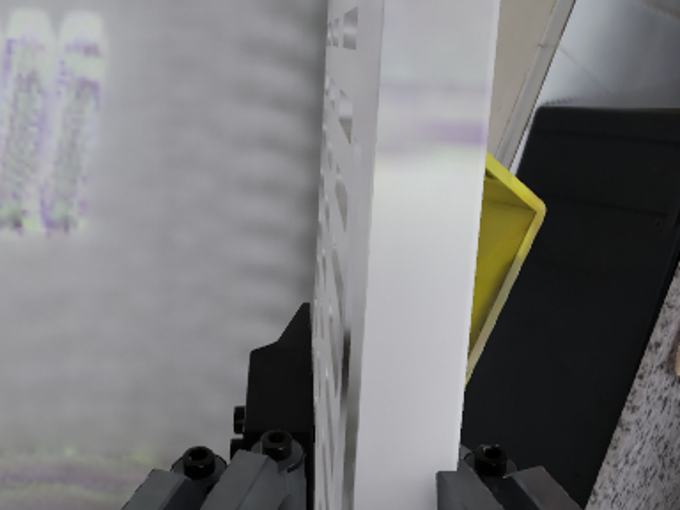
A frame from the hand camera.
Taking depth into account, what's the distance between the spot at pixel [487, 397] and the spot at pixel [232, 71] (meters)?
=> 1.667 m.
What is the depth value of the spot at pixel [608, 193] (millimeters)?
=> 1847 mm.
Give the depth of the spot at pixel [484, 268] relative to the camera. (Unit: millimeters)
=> 1208 mm.
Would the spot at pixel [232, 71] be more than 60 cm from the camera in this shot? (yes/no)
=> No.
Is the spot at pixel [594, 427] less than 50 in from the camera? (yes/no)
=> No.
